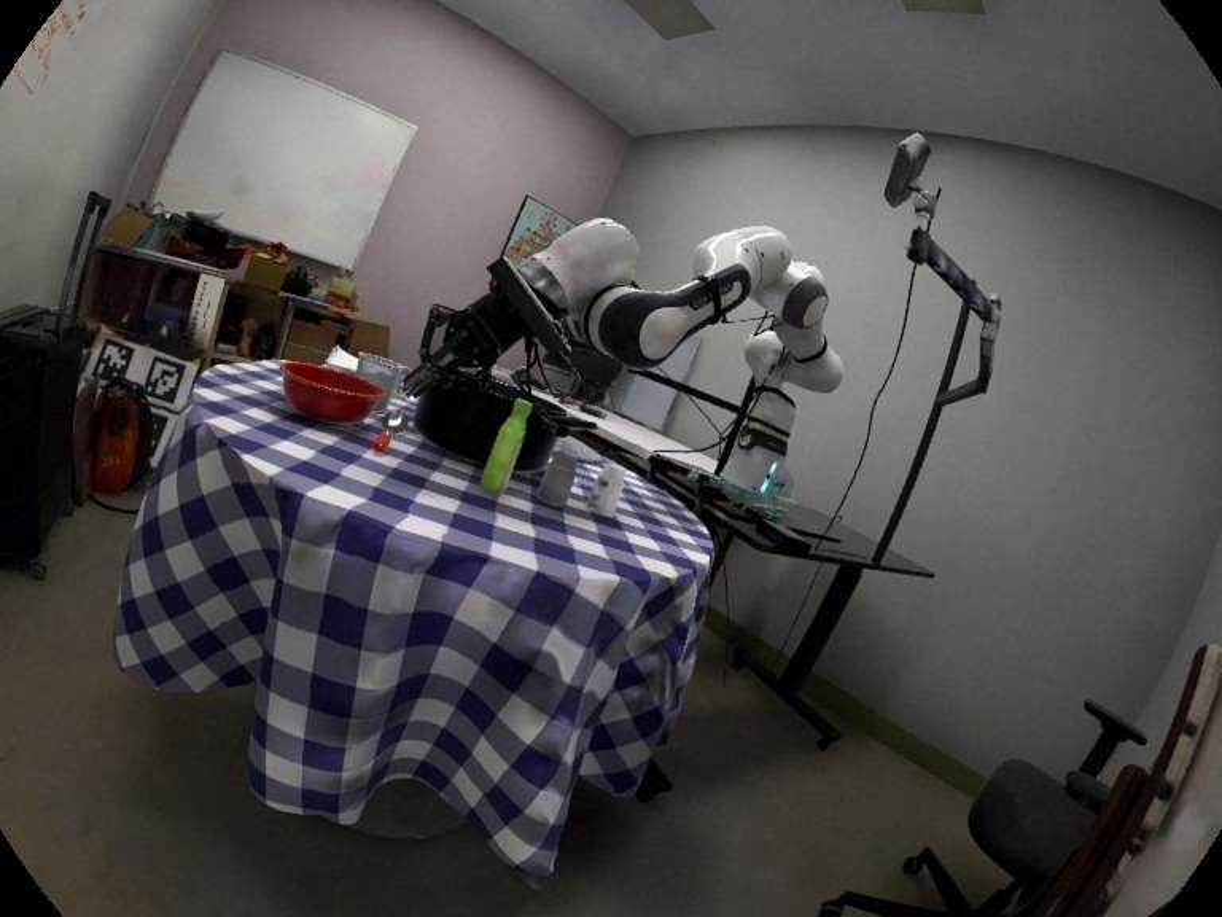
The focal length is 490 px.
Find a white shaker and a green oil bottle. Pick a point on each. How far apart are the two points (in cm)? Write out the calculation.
White shaker: pixel (611, 476), depth ≈ 68.9 cm
Green oil bottle: pixel (498, 476), depth ≈ 59.9 cm
Gap across the image ≈ 14.0 cm
Depth gap = 68.9 - 59.9 = 9.0 cm
Total distance = √(gap across the image² + depth gap²) = √(14.0² + 9.0²) = 16.6 cm
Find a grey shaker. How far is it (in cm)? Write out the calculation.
Pixel: (551, 481)
Opposite edges: (549, 504), (571, 452)
Apparent size = √((571 - 549)² + (504 - 452)²) = 56 px
Actual size ≈ 7.5 cm
Distance = focal length × actual size / apparent size = 490 × 7.5 / 56 = 65.6 cm
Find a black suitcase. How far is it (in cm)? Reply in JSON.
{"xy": [64, 368], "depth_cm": 69.6}
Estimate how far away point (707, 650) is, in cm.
201.3
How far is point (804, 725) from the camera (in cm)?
160.8
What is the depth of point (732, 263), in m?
0.653
